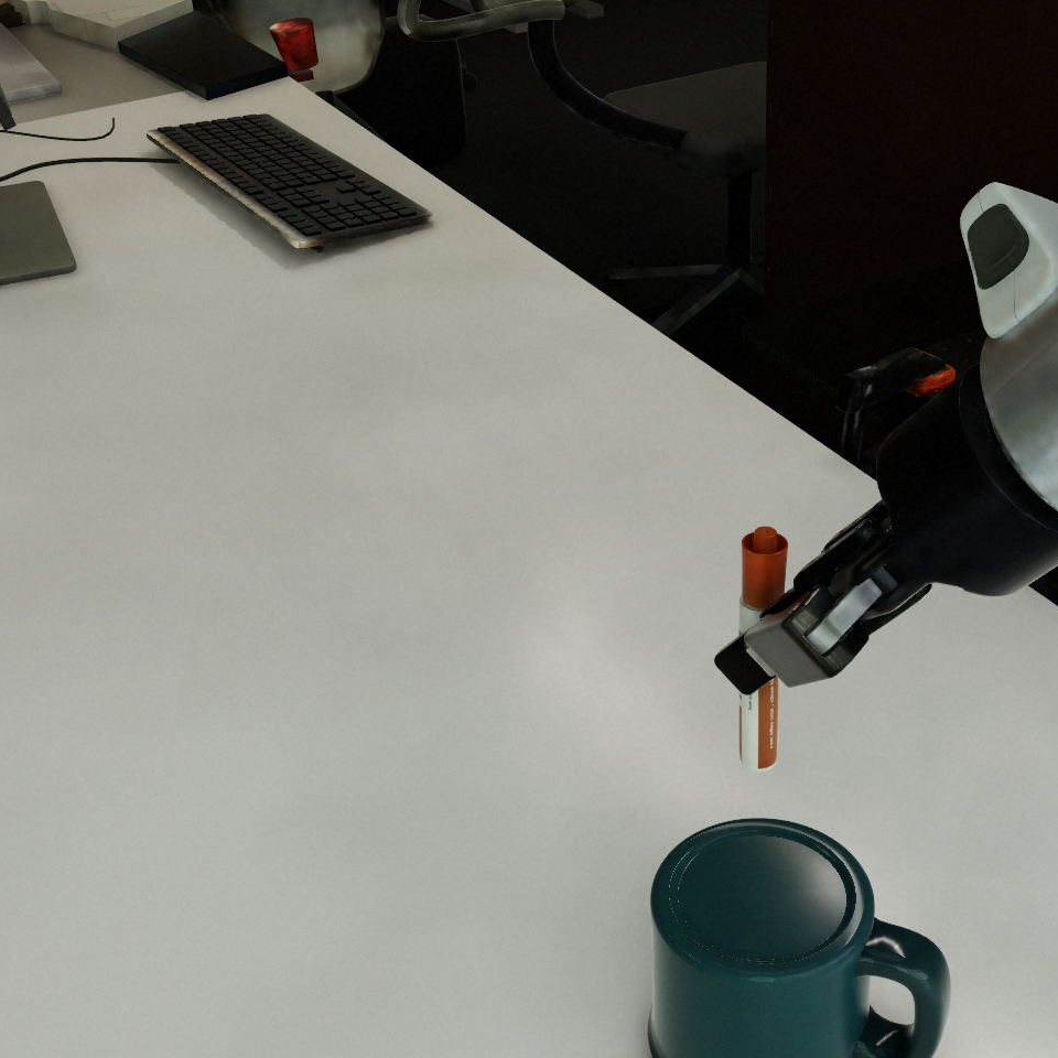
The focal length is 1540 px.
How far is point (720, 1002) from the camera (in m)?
0.650
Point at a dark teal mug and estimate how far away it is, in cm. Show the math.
Pixel: (737, 952)
Edges: (651, 937), (926, 937)
Span in pixels = 926 - 651 = 275 px
Physical span ≈ 11.9 cm
Distance from the camera = focal length * physical span / span in pixels = 1540 * 11.9 / 275 = 66.6 cm
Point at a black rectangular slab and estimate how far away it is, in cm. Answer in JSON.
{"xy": [236, 61], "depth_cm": 213.0}
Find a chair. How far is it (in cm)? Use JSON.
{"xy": [442, 31], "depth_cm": 240.6}
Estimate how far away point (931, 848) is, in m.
0.824
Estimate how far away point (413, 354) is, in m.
1.362
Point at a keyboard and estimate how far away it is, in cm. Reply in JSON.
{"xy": [262, 184], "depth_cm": 168.3}
